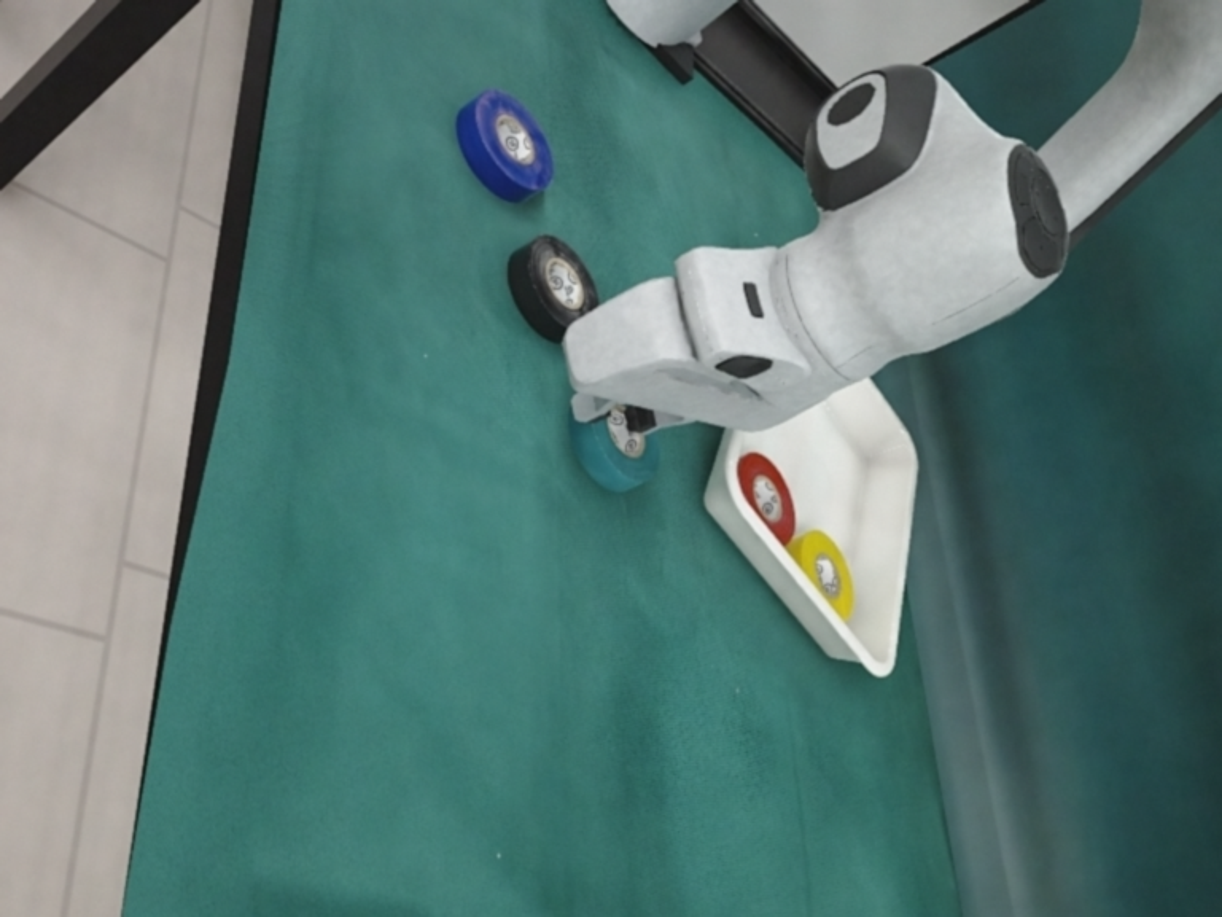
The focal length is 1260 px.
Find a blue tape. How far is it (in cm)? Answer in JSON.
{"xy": [494, 124], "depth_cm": 83.9}
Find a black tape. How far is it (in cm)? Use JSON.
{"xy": [537, 300], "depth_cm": 81.0}
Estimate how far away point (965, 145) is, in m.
0.66
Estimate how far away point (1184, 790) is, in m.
0.95
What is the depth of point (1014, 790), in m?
1.03
